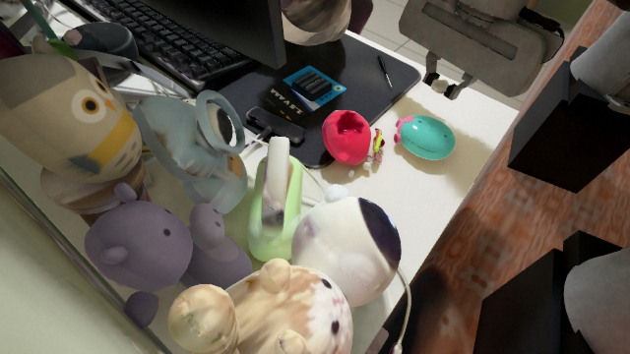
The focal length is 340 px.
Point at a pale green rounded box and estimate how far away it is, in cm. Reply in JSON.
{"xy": [267, 202], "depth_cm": 29.7}
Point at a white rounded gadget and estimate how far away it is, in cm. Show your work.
Position in the image: (332, 231)
Edge pixels: (306, 212), (393, 278)
Size in the image = sqrt((393 - 306)^2 + (278 - 212)^2) = 109 px
True size ≈ 9.5 cm
Distance from the camera = focal length * true size / size in the image = 340 * 9.5 / 109 = 29.6 cm
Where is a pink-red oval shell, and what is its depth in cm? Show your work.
Position in the image: (344, 147)
Edge pixels: (346, 110), (346, 164)
Size in the image = 164 - 110 = 54 px
True size ≈ 7.0 cm
Distance from the camera = focal length * true size / size in the image = 340 * 7.0 / 54 = 44.1 cm
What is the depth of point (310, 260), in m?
0.290
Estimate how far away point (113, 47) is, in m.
0.502
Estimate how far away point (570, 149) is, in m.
0.647
